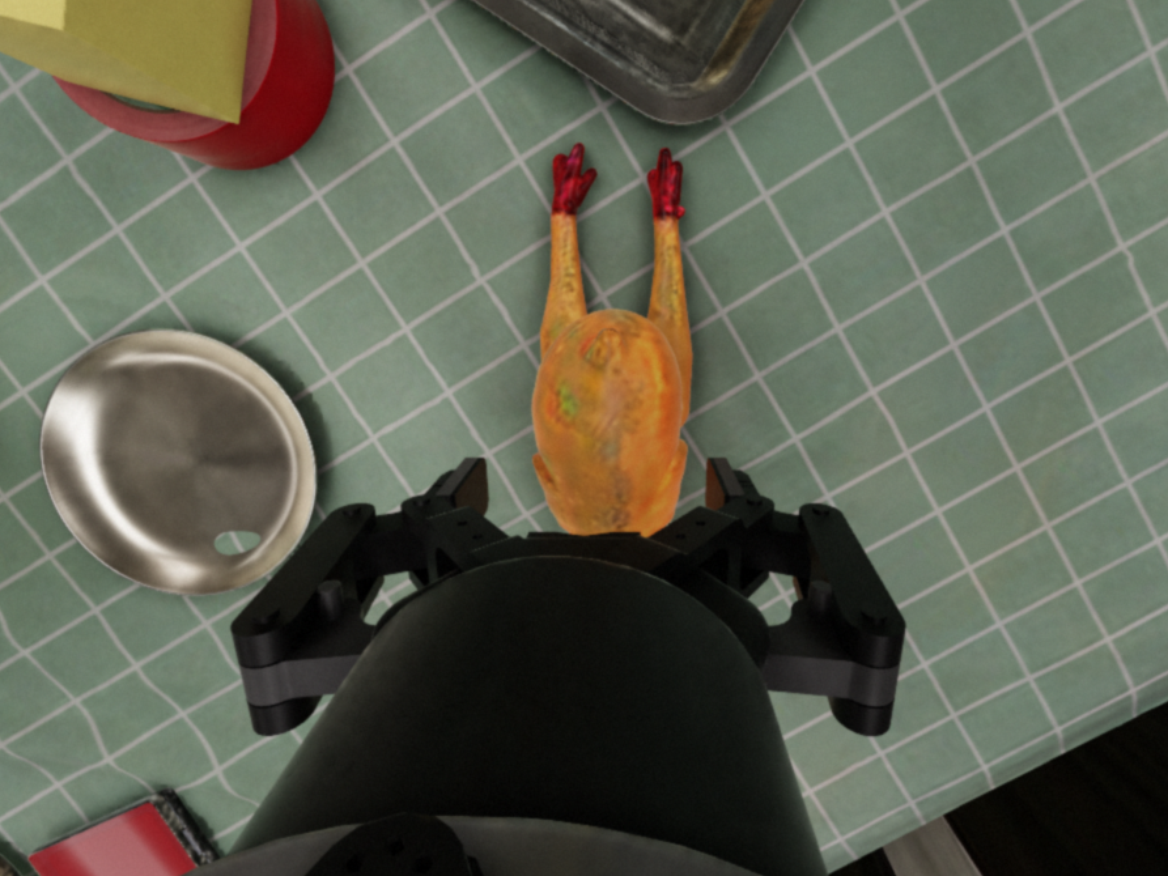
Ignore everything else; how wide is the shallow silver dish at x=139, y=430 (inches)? About 5.6 inches across.
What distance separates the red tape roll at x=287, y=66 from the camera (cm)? Roughly 22.3 centimeters from the viewpoint.
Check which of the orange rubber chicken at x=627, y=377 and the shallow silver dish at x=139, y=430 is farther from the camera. Farther: the shallow silver dish
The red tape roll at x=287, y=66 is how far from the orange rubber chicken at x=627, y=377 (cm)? Straight line: 19.5 centimeters.
